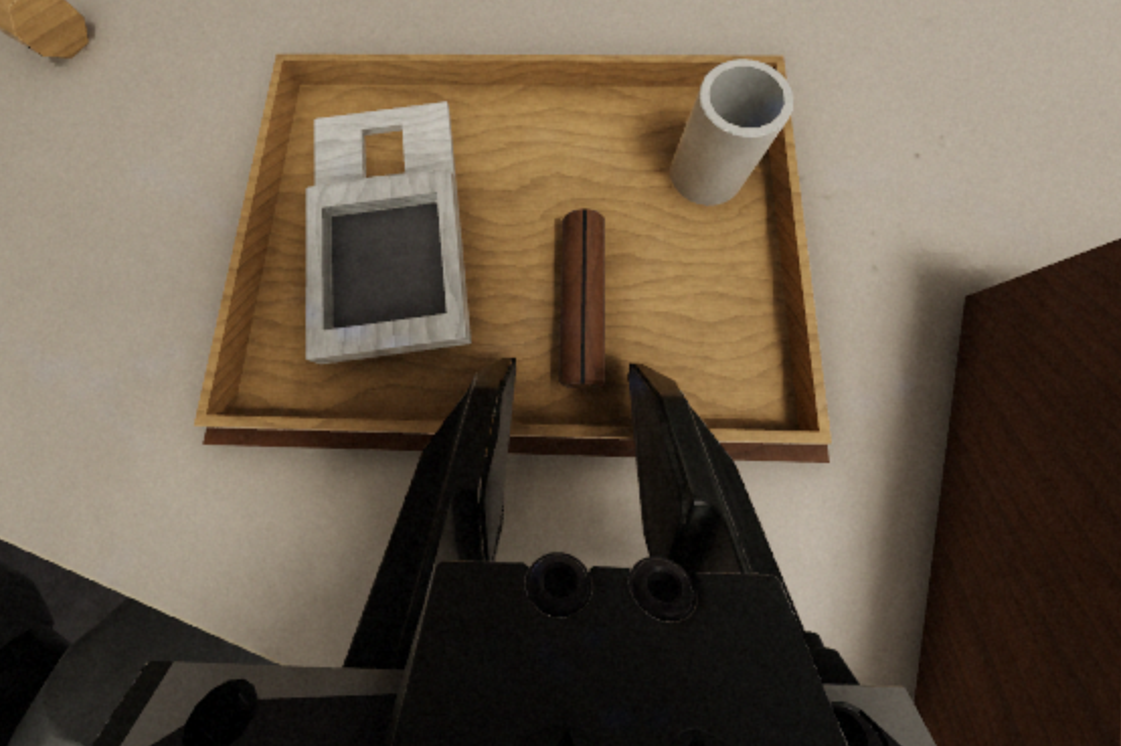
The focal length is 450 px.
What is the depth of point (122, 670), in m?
0.214
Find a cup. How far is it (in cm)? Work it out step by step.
Location: (727, 144)
Edges: (692, 108), (762, 155)
Span in pixels = √((762 - 692)² + (155 - 108)²) = 84 px
Actual span ≈ 2.3 cm
Depth = focal length · actual span / span in pixels = 450 · 2.3 / 84 = 12.3 cm
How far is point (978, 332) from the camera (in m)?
0.132
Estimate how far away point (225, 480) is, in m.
0.133
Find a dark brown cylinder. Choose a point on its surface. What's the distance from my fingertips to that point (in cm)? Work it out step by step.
Where the fingertips would meet: at (572, 366), depth ≈ 12.5 cm
Dark brown cylinder: at (575, 280), depth ≈ 12.8 cm
Ahead = object depth - fingertip depth = 12.8 - 12.5 = 0.3 cm
Right of the fingertips ≈ 0.1 cm
Down from the fingertips ≈ -2.4 cm
Total distance = √(ahead² + right² + down²) = √(0.3² + 0.1² + (-2.4)²) = 2.4 cm
